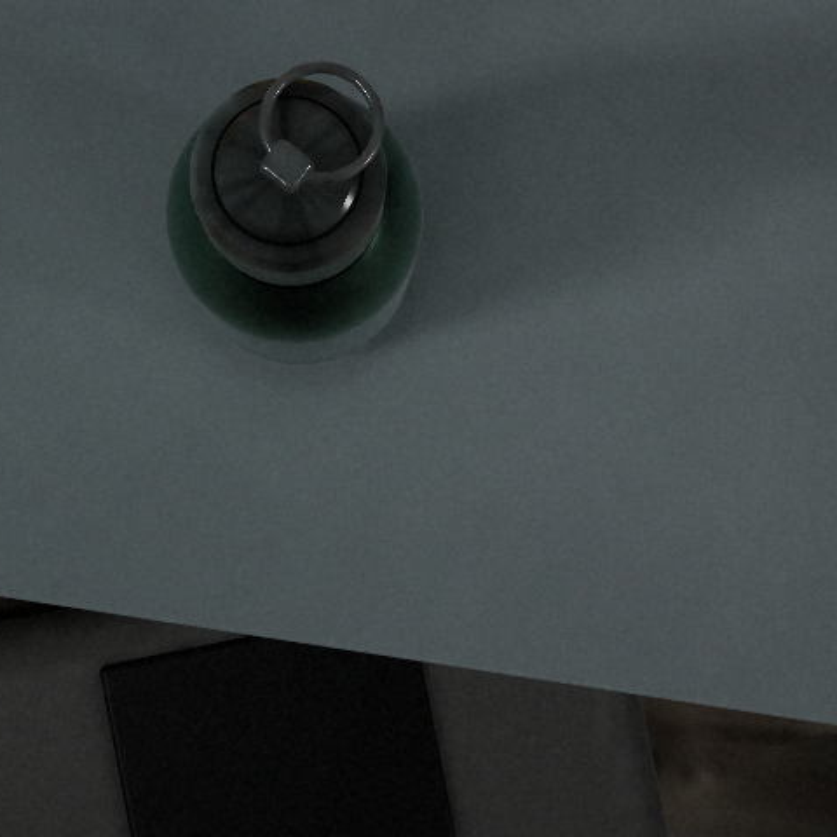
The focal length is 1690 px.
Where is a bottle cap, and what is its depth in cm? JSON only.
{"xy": [276, 218], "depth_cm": 37.2}
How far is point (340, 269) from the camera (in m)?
0.397
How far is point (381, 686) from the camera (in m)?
1.059
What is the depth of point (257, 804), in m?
1.054
